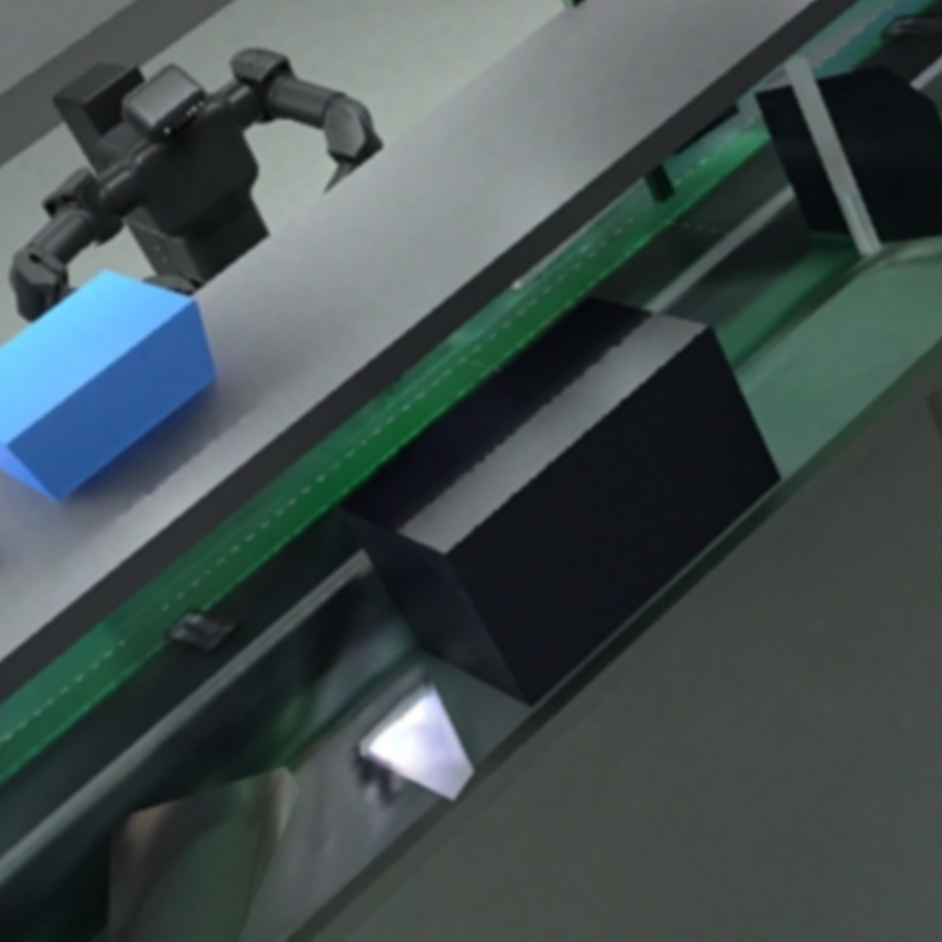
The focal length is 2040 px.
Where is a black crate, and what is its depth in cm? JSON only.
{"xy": [891, 157], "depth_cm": 346.2}
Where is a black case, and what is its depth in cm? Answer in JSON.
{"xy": [530, 567], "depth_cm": 293.1}
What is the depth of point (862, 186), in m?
3.528
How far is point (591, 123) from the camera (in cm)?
343.2
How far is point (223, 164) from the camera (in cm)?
412.6
